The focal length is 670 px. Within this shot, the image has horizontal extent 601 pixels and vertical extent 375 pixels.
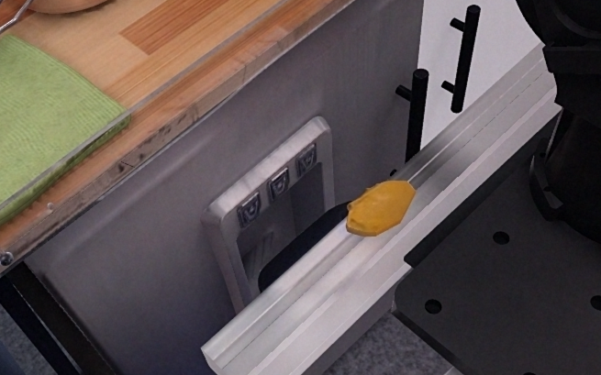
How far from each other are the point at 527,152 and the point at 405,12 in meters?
0.22

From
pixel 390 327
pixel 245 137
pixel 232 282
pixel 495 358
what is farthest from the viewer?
pixel 390 327

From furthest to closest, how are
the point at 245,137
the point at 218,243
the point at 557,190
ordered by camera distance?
the point at 218,243 > the point at 245,137 > the point at 557,190

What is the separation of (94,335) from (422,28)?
386mm

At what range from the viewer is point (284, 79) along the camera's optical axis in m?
0.44

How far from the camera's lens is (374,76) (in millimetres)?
520

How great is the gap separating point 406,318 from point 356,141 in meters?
0.32

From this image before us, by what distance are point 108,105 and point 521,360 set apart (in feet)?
0.74

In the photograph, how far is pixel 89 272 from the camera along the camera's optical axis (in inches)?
15.66

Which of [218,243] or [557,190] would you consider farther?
[218,243]

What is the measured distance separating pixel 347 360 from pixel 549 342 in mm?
674

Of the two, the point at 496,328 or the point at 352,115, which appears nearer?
the point at 496,328

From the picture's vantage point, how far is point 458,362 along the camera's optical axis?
240 mm

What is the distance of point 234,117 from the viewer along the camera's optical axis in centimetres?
42.0

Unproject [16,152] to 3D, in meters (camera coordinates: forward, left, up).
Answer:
(0.324, 0.141, 0.018)

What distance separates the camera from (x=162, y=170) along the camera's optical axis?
39.6 centimetres

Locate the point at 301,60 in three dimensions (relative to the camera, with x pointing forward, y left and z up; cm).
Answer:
(43.9, 0.0, 8.1)

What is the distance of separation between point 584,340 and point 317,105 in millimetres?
283

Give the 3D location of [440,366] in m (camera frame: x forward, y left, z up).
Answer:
(0.877, -0.179, -0.230)

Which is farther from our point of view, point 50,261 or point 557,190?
point 50,261

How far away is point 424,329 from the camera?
0.798 ft

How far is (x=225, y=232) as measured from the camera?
0.47 m

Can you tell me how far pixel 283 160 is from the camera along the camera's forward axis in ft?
1.55
